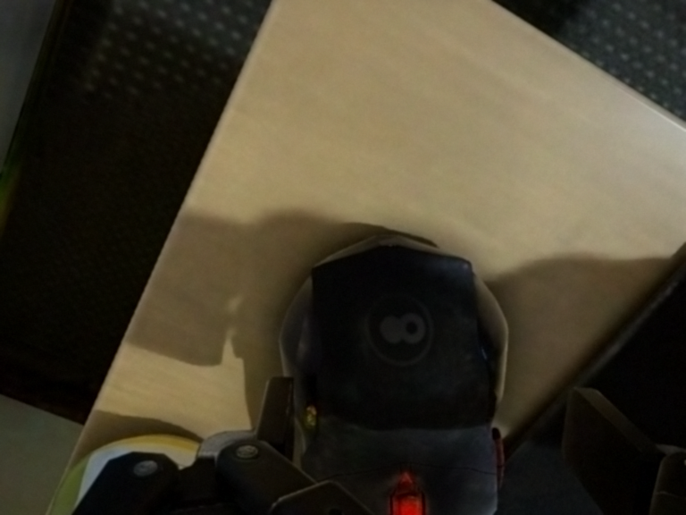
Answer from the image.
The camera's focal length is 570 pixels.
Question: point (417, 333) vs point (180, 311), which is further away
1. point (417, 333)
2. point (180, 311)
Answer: 2

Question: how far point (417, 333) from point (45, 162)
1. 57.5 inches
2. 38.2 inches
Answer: 2

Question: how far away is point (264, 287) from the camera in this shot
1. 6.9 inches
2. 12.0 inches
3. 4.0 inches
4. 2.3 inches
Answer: 1

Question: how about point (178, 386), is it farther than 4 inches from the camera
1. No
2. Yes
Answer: 2

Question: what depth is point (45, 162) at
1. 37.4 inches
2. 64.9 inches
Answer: 1

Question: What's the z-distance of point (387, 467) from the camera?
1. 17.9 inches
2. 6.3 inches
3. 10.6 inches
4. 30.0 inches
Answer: 2

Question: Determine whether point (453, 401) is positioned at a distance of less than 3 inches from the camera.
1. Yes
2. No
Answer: 2

